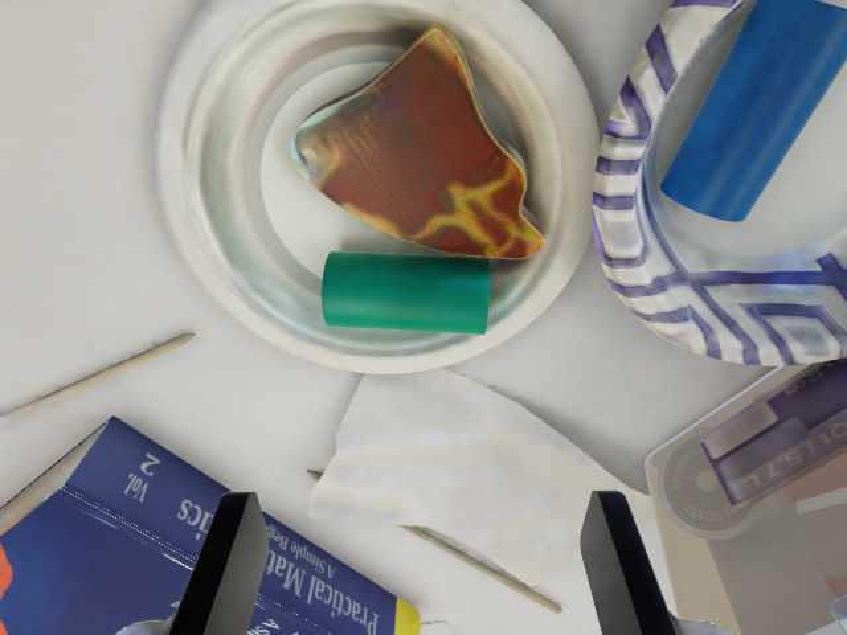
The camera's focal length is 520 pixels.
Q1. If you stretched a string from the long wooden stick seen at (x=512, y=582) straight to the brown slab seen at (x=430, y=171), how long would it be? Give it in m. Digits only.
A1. 0.283

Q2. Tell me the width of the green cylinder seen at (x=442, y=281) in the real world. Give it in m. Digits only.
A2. 0.028

